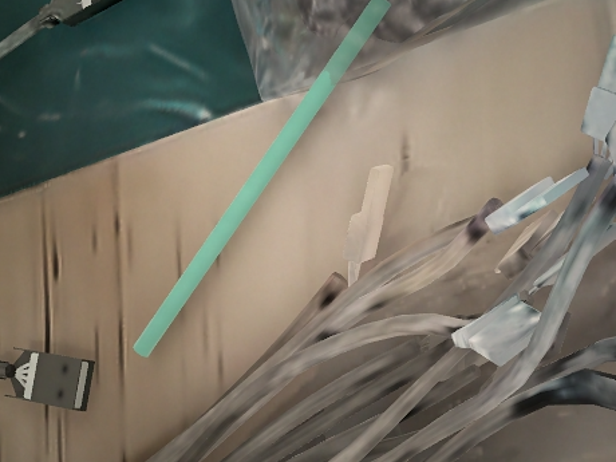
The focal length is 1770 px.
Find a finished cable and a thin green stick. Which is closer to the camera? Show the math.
Finished cable: at (72, 10), depth ≈ 44.6 cm
Thin green stick: at (174, 296), depth ≈ 39.7 cm
Depths: 39.7 < 44.6
Closer to the camera: thin green stick
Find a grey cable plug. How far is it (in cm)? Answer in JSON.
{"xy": [54, 375], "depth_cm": 42.0}
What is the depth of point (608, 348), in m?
0.30
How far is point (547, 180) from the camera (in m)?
0.31
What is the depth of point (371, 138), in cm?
37.2
